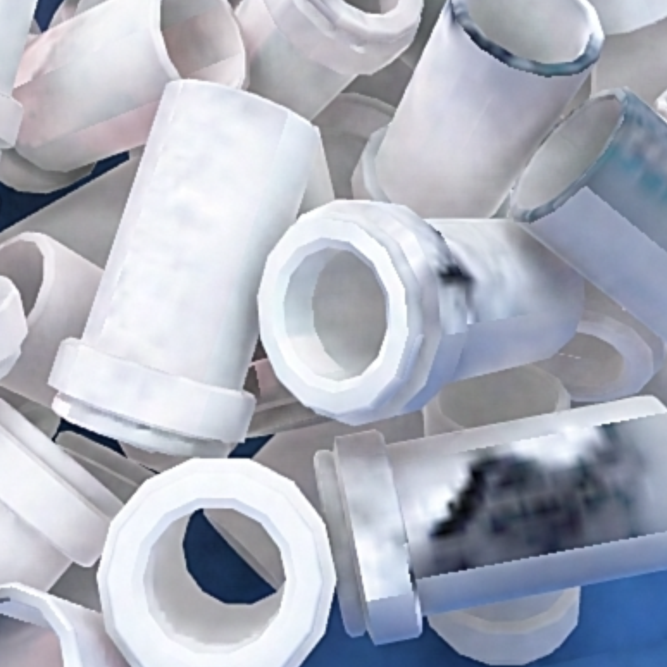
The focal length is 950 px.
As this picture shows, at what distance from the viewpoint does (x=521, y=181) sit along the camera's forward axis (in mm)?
146

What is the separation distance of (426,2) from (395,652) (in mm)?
125

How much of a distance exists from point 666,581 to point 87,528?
131mm

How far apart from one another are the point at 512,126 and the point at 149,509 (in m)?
0.078

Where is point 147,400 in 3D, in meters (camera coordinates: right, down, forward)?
(-0.024, 0.009, 0.124)

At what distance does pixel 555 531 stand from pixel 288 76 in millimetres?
88

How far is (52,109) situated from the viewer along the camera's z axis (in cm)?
15.7

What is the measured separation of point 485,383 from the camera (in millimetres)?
173

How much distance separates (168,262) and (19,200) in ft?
0.275

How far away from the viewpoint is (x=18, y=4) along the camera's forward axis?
143 mm

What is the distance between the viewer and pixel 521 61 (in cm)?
13.5

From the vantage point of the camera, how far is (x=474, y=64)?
137 mm

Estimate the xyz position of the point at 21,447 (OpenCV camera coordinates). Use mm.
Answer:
(-43, 16, 131)

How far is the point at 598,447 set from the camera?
0.431 feet

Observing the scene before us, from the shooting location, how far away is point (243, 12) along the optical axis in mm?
166

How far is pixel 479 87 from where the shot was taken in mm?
140

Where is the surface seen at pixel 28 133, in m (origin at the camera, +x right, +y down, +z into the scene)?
(-0.054, -0.035, 0.163)

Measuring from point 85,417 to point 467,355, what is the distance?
0.171 feet
